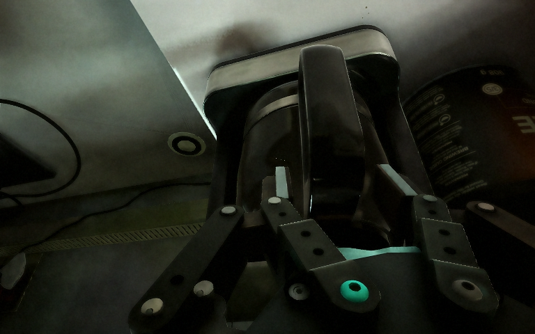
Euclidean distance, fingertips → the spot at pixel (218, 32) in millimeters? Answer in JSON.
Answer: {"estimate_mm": 215}
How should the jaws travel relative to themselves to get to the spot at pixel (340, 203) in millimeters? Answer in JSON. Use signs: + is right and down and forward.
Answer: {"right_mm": 12, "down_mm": 24, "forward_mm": 15}
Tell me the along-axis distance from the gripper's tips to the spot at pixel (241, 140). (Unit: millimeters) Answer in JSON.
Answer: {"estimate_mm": 195}
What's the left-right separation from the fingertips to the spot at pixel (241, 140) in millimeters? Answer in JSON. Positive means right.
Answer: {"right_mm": -70}
